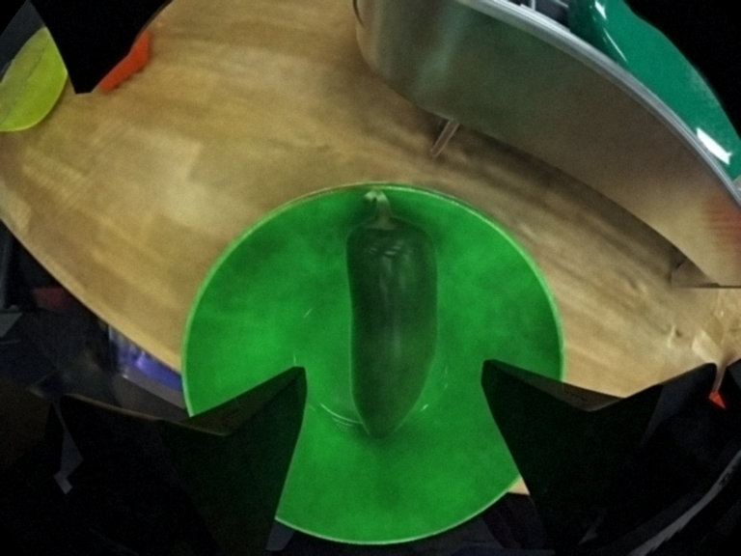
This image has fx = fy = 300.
alignment move for pixel (348, 319)? Answer: Left by 20 millimetres, up by 2 millimetres.
how far r the fingers from pixel (439, 473) Answer: 75 millimetres.
what correction lines the end effector up with pixel (208, 342)? horizontal and vertical Answer: Left by 76 millimetres, up by 9 millimetres.
please estimate depth for pixel (348, 319) Answer: 169 millimetres.
how far do the fingers have to go forward to get to pixel (208, 342) Answer: 9 millimetres.
